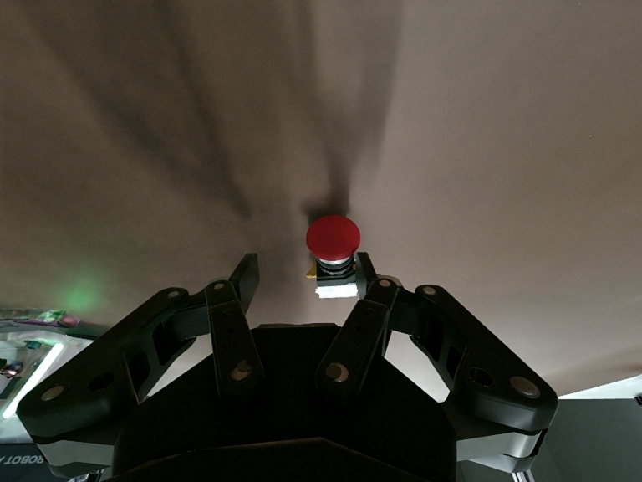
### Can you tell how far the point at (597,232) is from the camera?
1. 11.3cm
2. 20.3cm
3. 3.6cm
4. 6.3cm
2

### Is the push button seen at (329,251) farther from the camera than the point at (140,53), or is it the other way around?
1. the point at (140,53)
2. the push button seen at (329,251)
2

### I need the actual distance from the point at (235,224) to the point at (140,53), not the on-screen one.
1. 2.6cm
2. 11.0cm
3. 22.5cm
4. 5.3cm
2

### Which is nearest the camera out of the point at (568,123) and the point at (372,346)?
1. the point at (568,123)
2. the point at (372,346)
2

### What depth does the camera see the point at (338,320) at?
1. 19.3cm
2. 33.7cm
2

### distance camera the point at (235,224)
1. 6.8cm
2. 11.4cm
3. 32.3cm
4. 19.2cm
4

